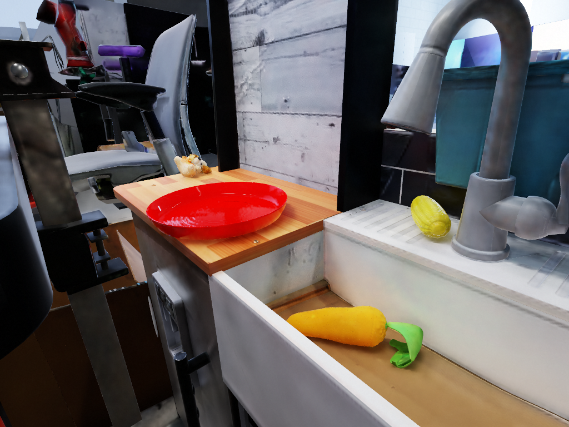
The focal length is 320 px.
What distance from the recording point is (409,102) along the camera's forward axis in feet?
0.75

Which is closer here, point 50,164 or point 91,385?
point 50,164

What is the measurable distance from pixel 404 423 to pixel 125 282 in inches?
41.24

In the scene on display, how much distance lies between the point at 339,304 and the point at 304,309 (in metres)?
0.05

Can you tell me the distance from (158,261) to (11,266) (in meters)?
0.49

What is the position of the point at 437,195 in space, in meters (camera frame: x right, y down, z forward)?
(0.193, -0.022, 0.405)

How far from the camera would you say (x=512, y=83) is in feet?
0.83

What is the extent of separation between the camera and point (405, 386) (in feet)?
0.93

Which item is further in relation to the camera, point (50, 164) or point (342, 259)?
point (342, 259)

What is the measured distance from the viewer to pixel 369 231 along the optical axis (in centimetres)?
37.3

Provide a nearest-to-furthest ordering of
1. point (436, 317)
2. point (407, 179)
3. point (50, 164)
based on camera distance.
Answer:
point (50, 164), point (436, 317), point (407, 179)

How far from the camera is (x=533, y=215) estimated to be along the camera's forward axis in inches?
10.20

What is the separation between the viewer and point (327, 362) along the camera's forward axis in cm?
21.3

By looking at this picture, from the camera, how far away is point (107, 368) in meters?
0.22

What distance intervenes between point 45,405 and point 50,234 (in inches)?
27.41

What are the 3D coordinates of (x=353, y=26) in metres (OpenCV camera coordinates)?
(0.077, -0.209, 0.361)

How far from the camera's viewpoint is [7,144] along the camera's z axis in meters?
0.14
